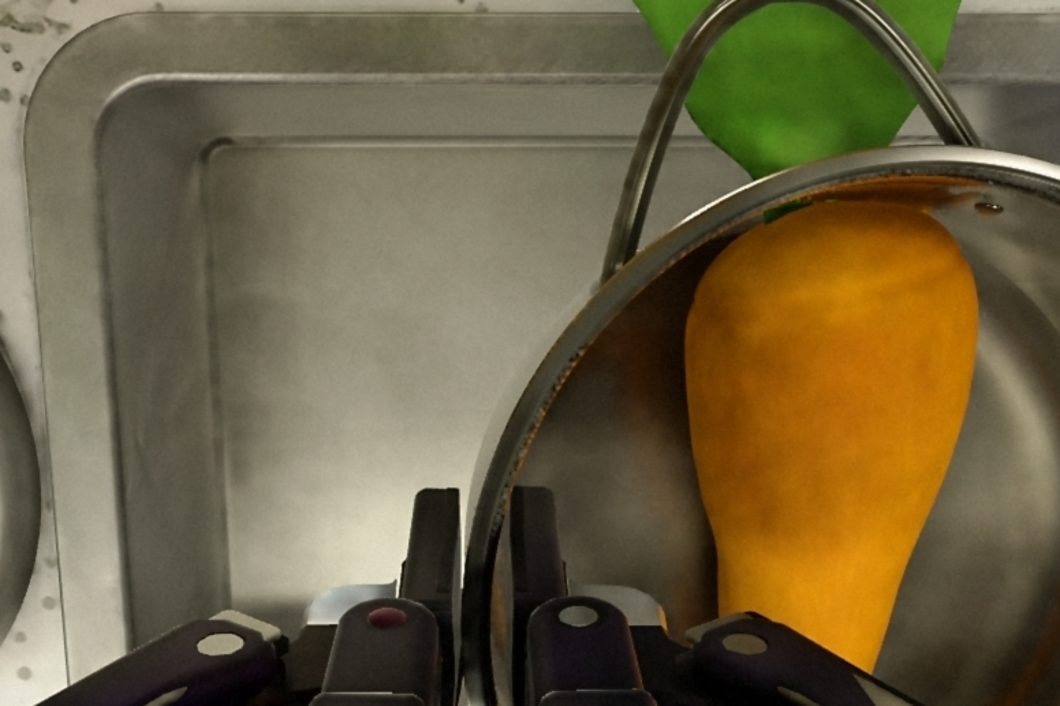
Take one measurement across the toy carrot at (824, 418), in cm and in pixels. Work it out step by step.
Physical size ≈ 4.3 cm
Edges: (685, 372), (950, 460)
Size in pixels = √((950 - 685)² + (460 - 372)²) = 279 px
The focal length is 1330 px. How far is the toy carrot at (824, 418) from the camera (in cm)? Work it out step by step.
Depth = focal length × physical size / size in pixels = 1330 × 4.3 / 279 = 20.5 cm
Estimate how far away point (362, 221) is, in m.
0.347
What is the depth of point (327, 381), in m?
0.357
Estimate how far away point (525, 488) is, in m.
0.195
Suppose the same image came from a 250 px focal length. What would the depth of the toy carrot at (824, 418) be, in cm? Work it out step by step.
Depth = focal length × physical size / size in pixels = 250 × 4.3 / 279 = 3.9 cm
